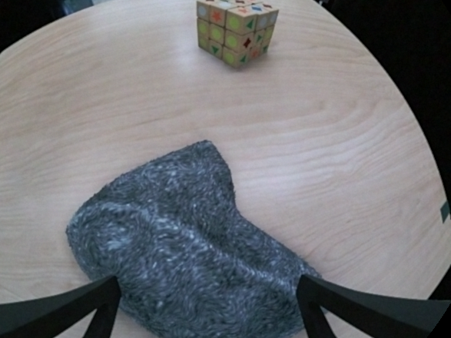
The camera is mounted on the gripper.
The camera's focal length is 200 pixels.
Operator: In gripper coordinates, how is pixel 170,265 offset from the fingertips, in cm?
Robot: left 1.8 centimeters / up 1.1 centimeters / forward 0.7 centimeters
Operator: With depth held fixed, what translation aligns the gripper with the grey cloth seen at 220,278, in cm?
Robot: right 0.6 centimeters / up 0.2 centimeters
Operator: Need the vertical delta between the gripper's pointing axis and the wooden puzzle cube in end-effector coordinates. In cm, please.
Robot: up 15.9 centimeters
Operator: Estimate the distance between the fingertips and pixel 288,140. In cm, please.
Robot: 12.1 centimeters
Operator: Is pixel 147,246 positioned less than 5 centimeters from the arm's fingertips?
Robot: yes
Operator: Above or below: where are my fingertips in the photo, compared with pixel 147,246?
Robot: below
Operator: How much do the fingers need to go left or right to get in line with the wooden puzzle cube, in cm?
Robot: right 3.0 centimeters
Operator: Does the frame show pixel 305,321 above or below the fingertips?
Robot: below
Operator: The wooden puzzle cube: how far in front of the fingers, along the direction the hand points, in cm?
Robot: 7.8 centimeters
